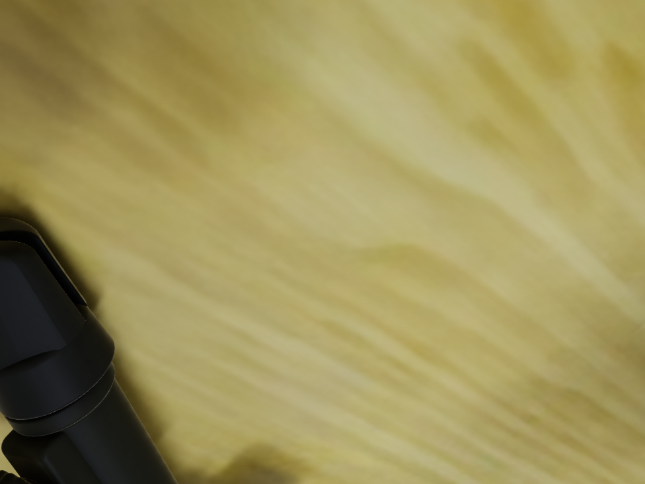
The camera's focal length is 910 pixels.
Using depth, how far is point [256, 188] from point [492, 213] in meters? Reply in plain English.
Answer:
Measured point to point, point [256, 188] and point [492, 213] are 0.055 m apart.
How far does point [575, 201] lie from the point of view of this shot in meters? Reply in plain English.
Answer:
The distance between the lens and point [575, 201] is 0.206 m.
Figure out whether point [256, 188] or point [70, 41] is nearer the camera. Reply in plain English.
Answer:
Between point [70, 41] and point [256, 188], the one more in the foreground is point [70, 41].
So how far is point [575, 201] from point [240, 47] in meters? Reply in plain English.
Answer:
The actual distance between point [575, 201] and point [240, 47] is close to 0.088 m.
Okay, how far behind point [240, 47] does point [392, 207] sit in meters? Reply in plain English.
Answer:
The depth of point [392, 207] minus the depth of point [240, 47] comes out to 0.031 m.
Please report the distance between the lens and point [478, 256]. [meters] Reply in plain English.
Answer:
The distance from the camera to point [478, 256] comes out to 0.209 m.
How far does the camera sit from point [492, 213] in meters? Reply in plain English.
Answer:
From the viewpoint of this photo, point [492, 213] is 0.202 m away.
